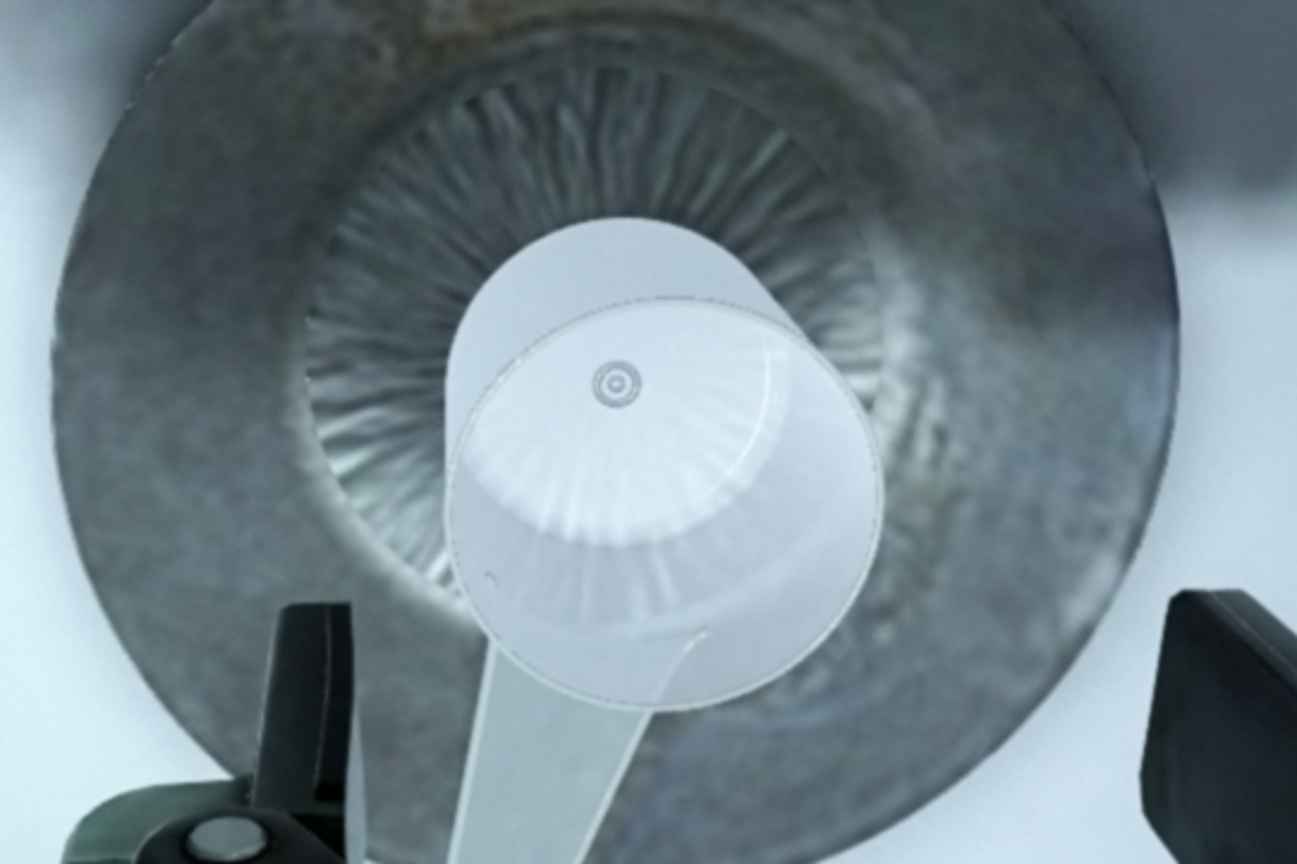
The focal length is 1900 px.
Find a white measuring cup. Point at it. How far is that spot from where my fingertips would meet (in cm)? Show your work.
Where the fingertips would meet: at (740, 666), depth ≈ 16.8 cm
White measuring cup: at (664, 561), depth ≈ 24.7 cm
Ahead = object depth - fingertip depth = 24.7 - 16.8 = 7.9 cm
Right of the fingertips ≈ 0.3 cm
Down from the fingertips ≈ -0.7 cm
Total distance = √(ahead² + right² + down²) = √(7.9² + 0.3² + (-0.7)²) = 7.9 cm
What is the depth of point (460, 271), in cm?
24.3
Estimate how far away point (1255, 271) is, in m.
0.246
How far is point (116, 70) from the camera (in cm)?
23.5
